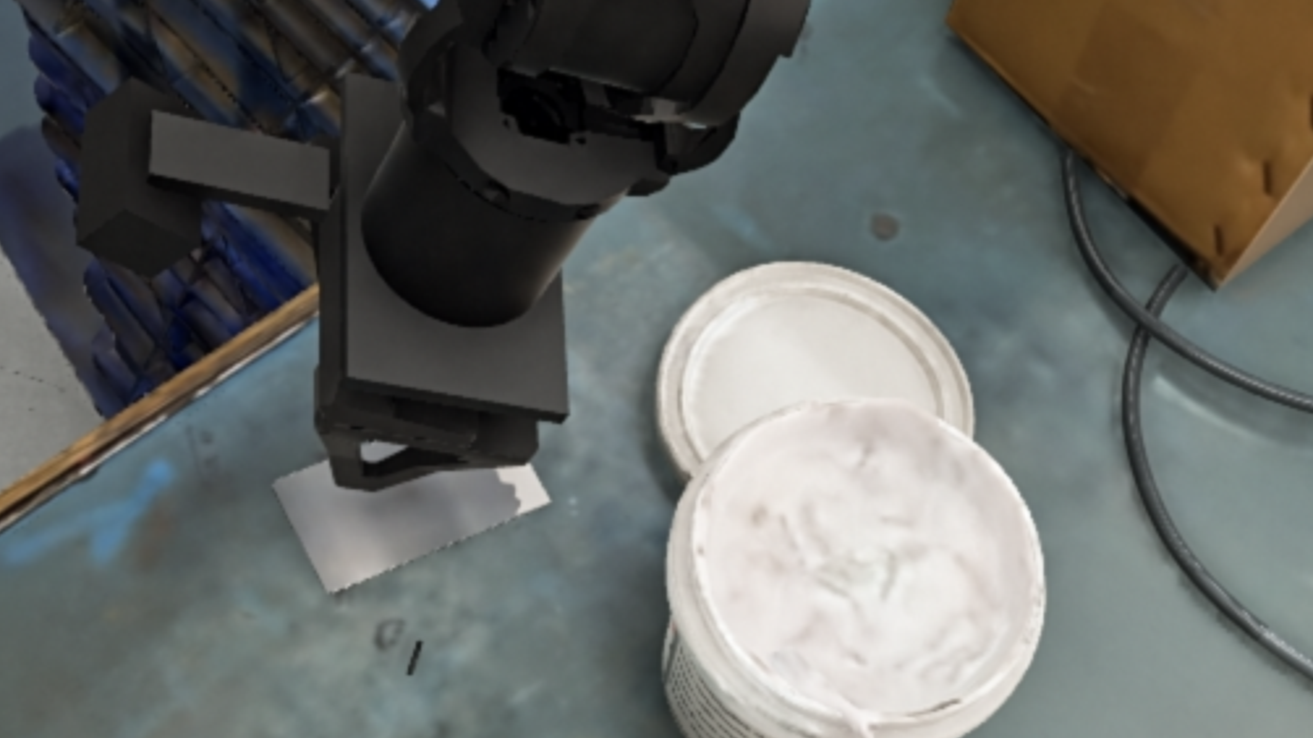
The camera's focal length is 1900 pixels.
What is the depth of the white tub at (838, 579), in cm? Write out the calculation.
Actual size ≈ 12.4 cm
Edges: (666, 597), (1042, 597)
Apparent size = 1042 - 666 = 376 px
Depth = focal length × actual size / apparent size = 1900 × 12.4 / 376 = 62.7 cm
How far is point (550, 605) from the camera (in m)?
0.711
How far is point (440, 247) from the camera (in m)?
0.503
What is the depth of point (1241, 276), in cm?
81.7
